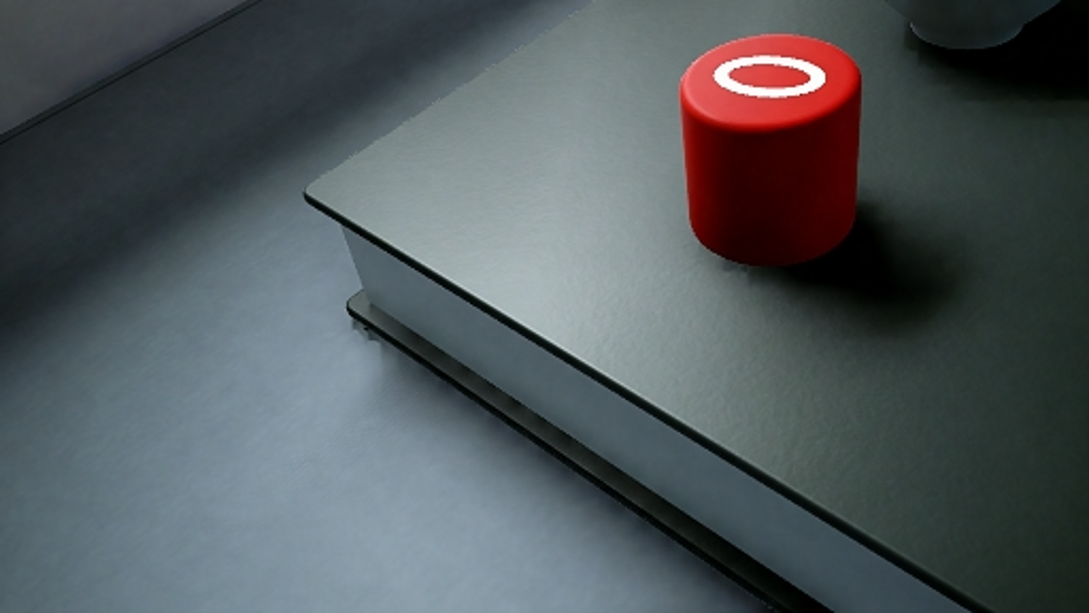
- Teleop here, how wide is the red cylinder so I can set the jaws? Answer in a sentence.
- The red cylinder is roughly 3 centimetres across.
